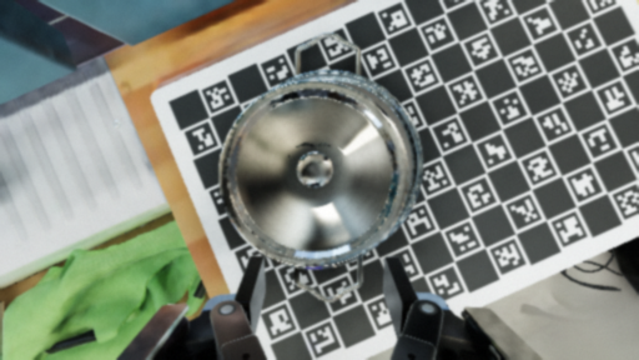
Query: In the actual world, point <266, 20> is how far from point <602, 244>?
(A) 26 cm (B) 19 cm (C) 37 cm
Result: A
Query: what depth is point <266, 20> at
(A) 25 cm (B) 12 cm
Result: A
Query: Compute the depth of point <161, 268> in camera coordinates.
(A) 113 cm (B) 61 cm (C) 211 cm (D) 33 cm
Result: D
Query: How far away does the silver pot lid seen at <341, 193> sit from the point where this was shot?
(A) 64 cm (B) 18 cm (C) 34 cm
Result: B
